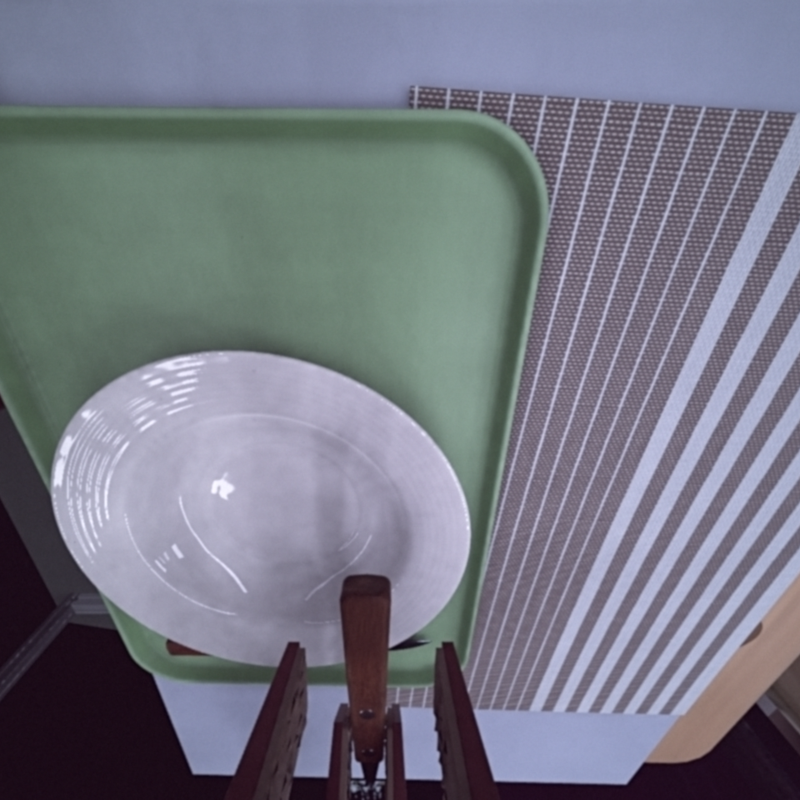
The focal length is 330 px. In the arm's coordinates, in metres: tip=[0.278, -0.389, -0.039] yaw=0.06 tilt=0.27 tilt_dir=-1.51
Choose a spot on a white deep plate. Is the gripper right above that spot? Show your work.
White deep plate: at (235, 447)
Spot straight below the gripper: (372, 643)
Error right in the picture ≈ -0.079 m
Error up in the picture ≈ 0.020 m
Picture right, in the arm's axes = (cos(yaw), sin(yaw)) = (cos(0.06), sin(0.06)) = (0.998, 0.060)
Picture up, in the arm's axes = (-sin(yaw), cos(yaw)) = (-0.060, 0.998)
Move = error right · picture right + error up · picture up = -0.079 · (0.998, 0.060) + 0.020 · (-0.060, 0.998) = (-0.080, 0.015) m
Target = tip + move = (0.278, -0.389) + (-0.080, 0.015) = (0.198, -0.374) m
Length of the move = √((-0.080)² + 0.015²) = 0.081 m
Lined up (within 0.02 m)? 0.081 ≥ 0.02, so no
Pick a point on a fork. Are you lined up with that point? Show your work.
Fork: at (368, 686)
Spot straight below the gripper: (372, 643)
Error right in the picture ≈ -0.001 m
Error up in the picture ≈ -0.023 m
Picture right, in the arm's axes = (cos(yaw), sin(yaw)) = (cos(0.06), sin(0.06)) = (0.998, 0.060)
Picture up, in the arm's axes = (-sin(yaw), cos(yaw)) = (-0.060, 0.998)
Move = error right · picture right + error up · picture up = -0.001 · (0.998, 0.060) + (-0.023) · (-0.060, 0.998) = (0.000, -0.023) m
Target = tip + move = (0.278, -0.389) + (0.000, -0.023) = (0.278, -0.412) m
Length of the move = √(0.000² + (-0.023)²) = 0.023 m
Lined up (within 0.02 m)? 0.023 ≥ 0.02, so no
